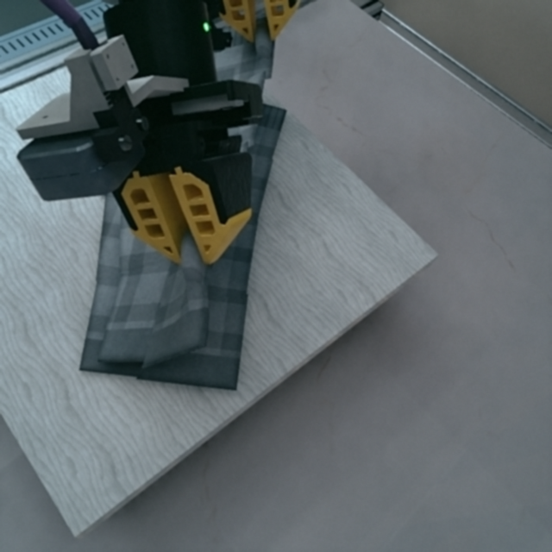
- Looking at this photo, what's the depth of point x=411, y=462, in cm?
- Its depth is about 47.9 centimeters.
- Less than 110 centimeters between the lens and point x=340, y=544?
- yes
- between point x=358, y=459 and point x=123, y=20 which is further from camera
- Point x=358, y=459 is farther.
